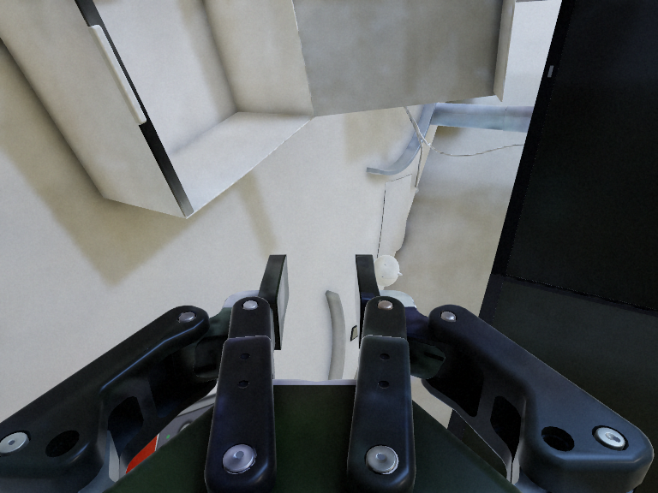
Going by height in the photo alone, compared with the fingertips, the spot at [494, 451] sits lower.
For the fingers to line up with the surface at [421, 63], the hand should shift 6.5 cm right.
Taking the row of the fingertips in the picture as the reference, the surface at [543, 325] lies below it.
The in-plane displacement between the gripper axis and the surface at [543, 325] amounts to 27.1 cm right and 20.7 cm down.
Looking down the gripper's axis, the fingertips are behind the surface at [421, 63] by 13.9 cm.
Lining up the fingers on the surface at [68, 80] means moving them 11.7 cm left and 7.7 cm up.
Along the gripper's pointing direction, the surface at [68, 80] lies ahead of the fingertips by 4.6 cm.
